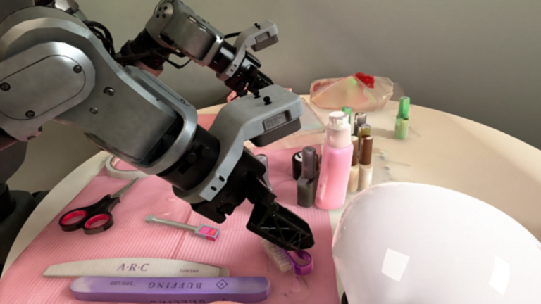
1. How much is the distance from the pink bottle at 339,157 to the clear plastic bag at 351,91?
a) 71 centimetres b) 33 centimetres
b)
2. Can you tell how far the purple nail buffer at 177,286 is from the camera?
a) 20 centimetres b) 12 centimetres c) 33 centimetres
c)
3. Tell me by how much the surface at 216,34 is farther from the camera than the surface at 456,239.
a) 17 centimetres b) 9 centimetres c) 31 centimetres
c)
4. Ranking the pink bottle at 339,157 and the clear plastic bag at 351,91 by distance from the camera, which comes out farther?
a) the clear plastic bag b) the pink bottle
a)
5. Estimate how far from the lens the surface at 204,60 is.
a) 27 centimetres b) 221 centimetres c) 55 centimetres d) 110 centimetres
c)
